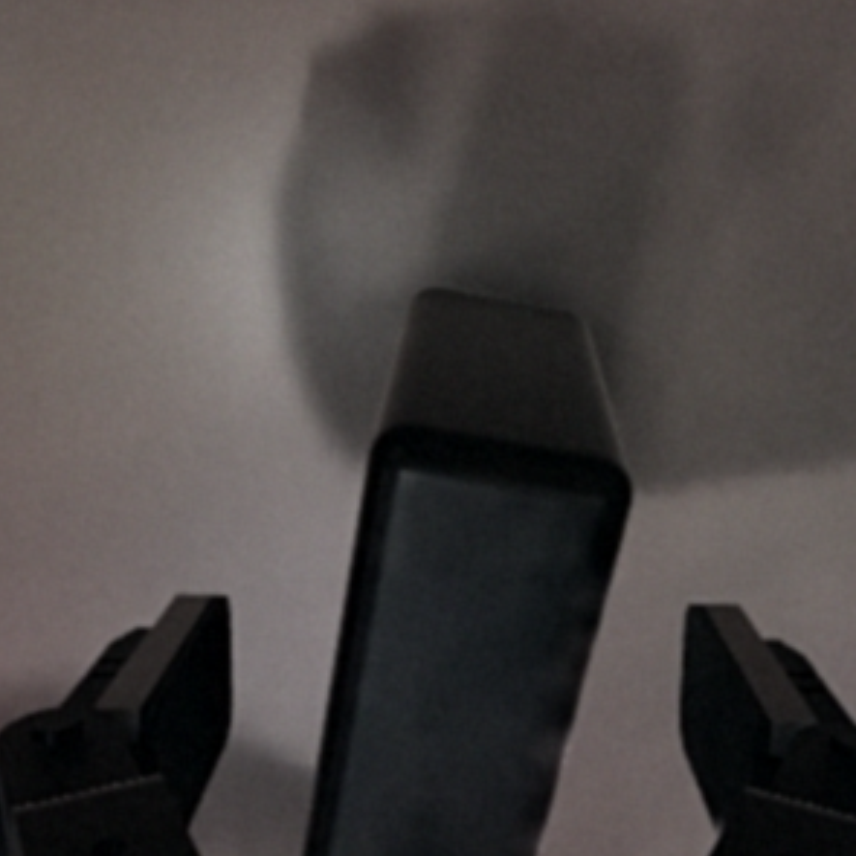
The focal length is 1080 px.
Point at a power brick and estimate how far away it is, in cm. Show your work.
Pixel: (494, 393)
Edges: (345, 585), (600, 628)
Apparent size = √((600 − 345)² + (628 − 585)²) = 259 px
Actual size ≈ 3.9 cm
Depth = focal length × actual size ÷ apparent size = 1080 × 3.9 ÷ 259 = 16.3 cm
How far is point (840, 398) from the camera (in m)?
0.242
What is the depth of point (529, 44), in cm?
21.9
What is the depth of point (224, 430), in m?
0.251
